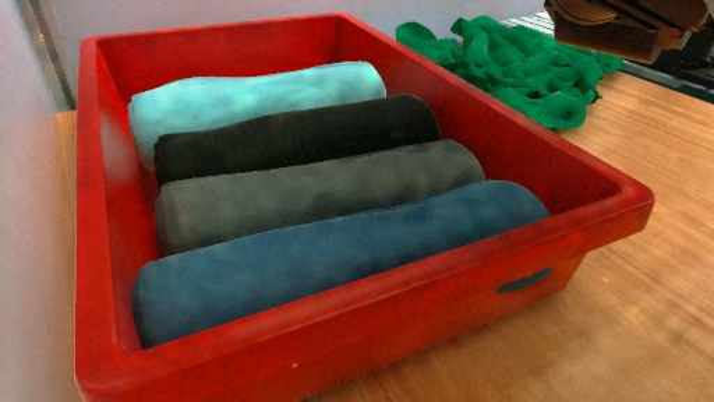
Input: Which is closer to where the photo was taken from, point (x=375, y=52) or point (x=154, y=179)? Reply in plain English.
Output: Point (x=154, y=179).
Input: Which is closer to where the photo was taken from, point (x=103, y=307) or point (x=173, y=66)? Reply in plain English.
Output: Point (x=103, y=307).
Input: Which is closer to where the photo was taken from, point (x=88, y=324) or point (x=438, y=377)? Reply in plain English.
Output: Point (x=88, y=324).
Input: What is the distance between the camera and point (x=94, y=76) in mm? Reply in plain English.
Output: 377 mm, roughly.
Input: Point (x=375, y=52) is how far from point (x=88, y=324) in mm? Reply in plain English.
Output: The distance is about 398 mm.
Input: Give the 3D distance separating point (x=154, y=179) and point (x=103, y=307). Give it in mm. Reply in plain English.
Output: Roughly 239 mm.
